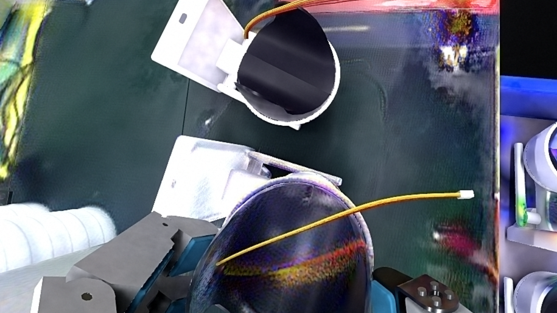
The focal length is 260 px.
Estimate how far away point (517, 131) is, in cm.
44.4
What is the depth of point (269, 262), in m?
0.177
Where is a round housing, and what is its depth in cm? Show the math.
Position in the image: (294, 64)
Edges: (251, 111), (326, 36)
Size in pixels = √((326 - 251)² + (111 - 36)²) = 106 px
Actual size ≈ 10.9 cm
Distance from the camera = focal length · actual size / size in pixels = 260 · 10.9 / 106 = 26.7 cm
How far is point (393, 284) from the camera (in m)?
0.139
